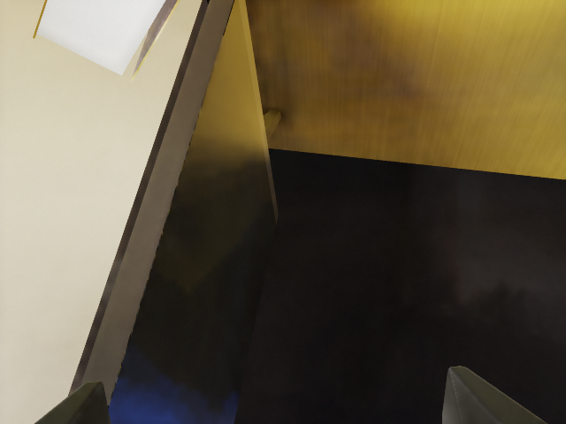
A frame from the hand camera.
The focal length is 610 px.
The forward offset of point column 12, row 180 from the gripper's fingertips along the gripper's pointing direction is 0.22 metres.
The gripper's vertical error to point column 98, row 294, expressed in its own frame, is 0.08 metres down.
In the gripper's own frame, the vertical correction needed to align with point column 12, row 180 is 0.05 metres down.
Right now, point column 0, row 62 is 0.34 metres from the gripper tips.
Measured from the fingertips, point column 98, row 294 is 0.20 metres away.
